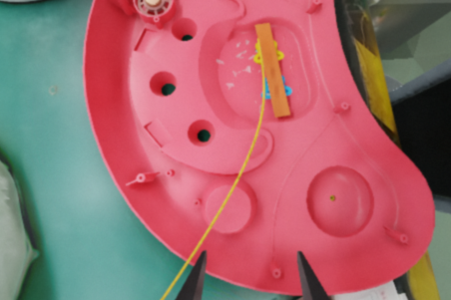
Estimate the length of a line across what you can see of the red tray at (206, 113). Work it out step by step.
Actual size ≈ 19.5 cm
Edge pixels: (94, 139), (354, 81)
Size in pixels = sqrt((354 - 94)^2 + (139 - 81)^2) = 266 px
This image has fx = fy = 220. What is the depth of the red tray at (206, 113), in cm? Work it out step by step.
Depth = focal length * actual size / size in pixels = 220 * 19.5 / 266 = 16.1 cm
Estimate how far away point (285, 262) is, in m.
0.163
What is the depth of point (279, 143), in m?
0.179
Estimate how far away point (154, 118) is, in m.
0.172
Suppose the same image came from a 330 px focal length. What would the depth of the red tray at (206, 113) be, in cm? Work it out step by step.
Depth = focal length * actual size / size in pixels = 330 * 19.5 / 266 = 24.2 cm
